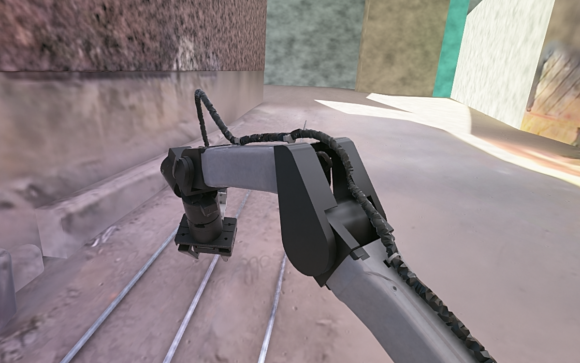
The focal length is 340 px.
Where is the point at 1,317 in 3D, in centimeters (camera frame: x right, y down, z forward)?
(-43.0, 20.3, 51.5)

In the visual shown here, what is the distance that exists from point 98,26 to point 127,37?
12.9 centimetres

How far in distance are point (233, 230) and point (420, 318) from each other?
0.41 metres

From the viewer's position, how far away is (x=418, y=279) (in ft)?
0.94

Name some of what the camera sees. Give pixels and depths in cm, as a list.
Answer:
- single long rebar (207,276): 64.8 cm

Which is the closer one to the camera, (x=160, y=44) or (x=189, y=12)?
(x=160, y=44)

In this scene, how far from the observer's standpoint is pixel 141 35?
1.02m

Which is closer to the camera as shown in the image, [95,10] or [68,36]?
[68,36]

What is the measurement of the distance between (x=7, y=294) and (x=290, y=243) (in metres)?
0.48

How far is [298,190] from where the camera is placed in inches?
12.20

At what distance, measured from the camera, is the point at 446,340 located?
10.35 inches

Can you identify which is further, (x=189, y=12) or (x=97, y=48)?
(x=189, y=12)

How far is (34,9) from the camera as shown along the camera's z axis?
0.63m

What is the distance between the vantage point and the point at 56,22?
685 mm

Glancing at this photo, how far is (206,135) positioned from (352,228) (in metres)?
0.43

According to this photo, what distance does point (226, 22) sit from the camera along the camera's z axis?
1.95 meters

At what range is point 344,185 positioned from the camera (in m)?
0.37

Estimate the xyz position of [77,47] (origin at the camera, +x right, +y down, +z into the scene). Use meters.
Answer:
(-0.460, -0.290, 0.748)
